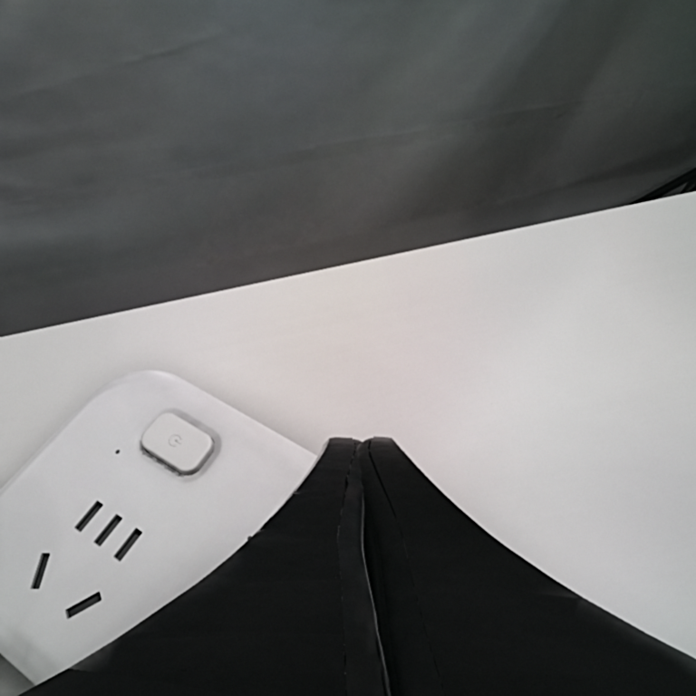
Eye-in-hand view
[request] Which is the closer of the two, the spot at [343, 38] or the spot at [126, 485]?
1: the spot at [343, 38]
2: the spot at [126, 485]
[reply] 2
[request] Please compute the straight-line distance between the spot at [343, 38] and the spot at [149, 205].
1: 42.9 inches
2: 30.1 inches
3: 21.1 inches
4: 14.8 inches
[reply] 4
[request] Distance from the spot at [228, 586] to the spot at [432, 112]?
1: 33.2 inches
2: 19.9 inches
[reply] 1
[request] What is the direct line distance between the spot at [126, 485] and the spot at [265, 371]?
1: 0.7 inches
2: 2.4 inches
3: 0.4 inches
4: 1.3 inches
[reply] 2
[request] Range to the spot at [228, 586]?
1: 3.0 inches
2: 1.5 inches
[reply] 2
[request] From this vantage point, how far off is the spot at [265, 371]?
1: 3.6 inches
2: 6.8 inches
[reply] 2
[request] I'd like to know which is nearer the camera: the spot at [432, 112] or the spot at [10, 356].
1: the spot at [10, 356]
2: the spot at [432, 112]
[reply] 1
